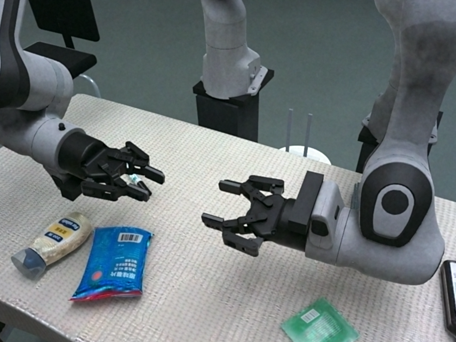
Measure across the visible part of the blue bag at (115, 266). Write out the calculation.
Real size ≈ 10.6 cm
Edges: (87, 261), (143, 272)
Apparent size = √((143 − 87)² + (272 − 261)²) = 57 px
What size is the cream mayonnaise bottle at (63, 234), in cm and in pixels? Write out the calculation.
Real size ≈ 11.1 cm
Edges: (38, 255), (86, 217)
Apparent size = √((86 − 38)² + (255 − 217)²) = 61 px
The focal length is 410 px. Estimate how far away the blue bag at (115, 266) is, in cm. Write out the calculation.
Depth = focal length × real size ÷ apparent size = 410 × 10.6 ÷ 57 = 76.2 cm
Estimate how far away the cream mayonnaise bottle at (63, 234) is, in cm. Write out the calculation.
Depth = focal length × real size ÷ apparent size = 410 × 11.1 ÷ 61 = 74.6 cm
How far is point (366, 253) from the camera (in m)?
0.561
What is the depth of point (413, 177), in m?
0.512
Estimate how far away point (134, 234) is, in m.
0.789
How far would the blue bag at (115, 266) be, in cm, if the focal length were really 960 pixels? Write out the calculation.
Depth = focal length × real size ÷ apparent size = 960 × 10.6 ÷ 57 = 178.5 cm
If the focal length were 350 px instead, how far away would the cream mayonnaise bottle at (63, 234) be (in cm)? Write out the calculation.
Depth = focal length × real size ÷ apparent size = 350 × 11.1 ÷ 61 = 63.7 cm
